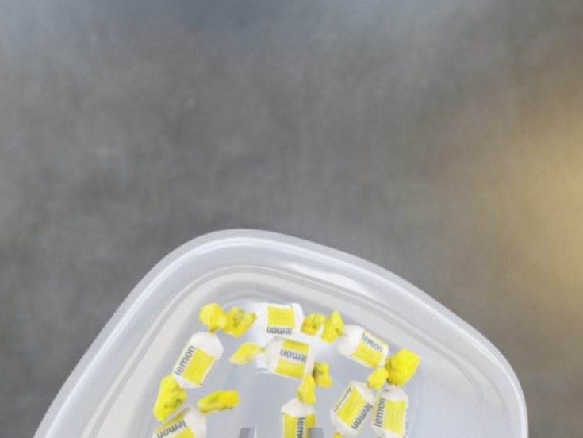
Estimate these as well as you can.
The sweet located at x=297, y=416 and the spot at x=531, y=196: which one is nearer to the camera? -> The sweet located at x=297, y=416
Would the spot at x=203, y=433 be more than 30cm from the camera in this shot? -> No
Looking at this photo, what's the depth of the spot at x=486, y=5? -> 23.1cm
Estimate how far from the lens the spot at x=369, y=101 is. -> 20.7cm
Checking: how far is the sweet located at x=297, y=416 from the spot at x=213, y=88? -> 16.4cm
